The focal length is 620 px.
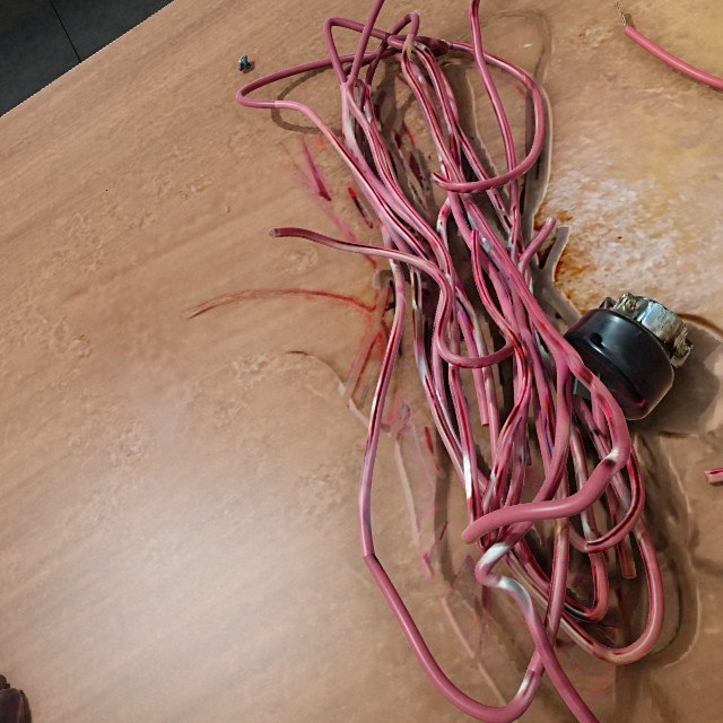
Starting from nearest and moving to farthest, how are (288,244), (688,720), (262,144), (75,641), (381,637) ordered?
(688,720) → (381,637) → (75,641) → (288,244) → (262,144)

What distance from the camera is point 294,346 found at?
258 mm

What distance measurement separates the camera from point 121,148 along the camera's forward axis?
1.152ft

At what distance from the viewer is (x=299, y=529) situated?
223 millimetres

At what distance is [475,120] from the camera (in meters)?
0.282

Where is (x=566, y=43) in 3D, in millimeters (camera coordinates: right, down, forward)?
(95, -147, 285)

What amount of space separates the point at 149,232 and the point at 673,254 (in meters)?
0.240

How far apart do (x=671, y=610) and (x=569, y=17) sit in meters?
0.260

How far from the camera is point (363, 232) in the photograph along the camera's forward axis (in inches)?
10.75

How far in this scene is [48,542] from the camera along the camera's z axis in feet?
0.827

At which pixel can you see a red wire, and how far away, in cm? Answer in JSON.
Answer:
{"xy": [704, 76], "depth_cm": 24.7}

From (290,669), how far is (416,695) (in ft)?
0.139

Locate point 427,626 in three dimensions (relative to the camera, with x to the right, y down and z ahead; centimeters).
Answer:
(2.1, 8.4, 19.6)

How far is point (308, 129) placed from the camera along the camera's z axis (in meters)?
0.312

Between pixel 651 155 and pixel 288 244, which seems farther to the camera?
pixel 288 244

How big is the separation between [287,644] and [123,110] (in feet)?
1.028

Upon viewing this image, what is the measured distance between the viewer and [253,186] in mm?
306

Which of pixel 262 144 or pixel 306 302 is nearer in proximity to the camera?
pixel 306 302
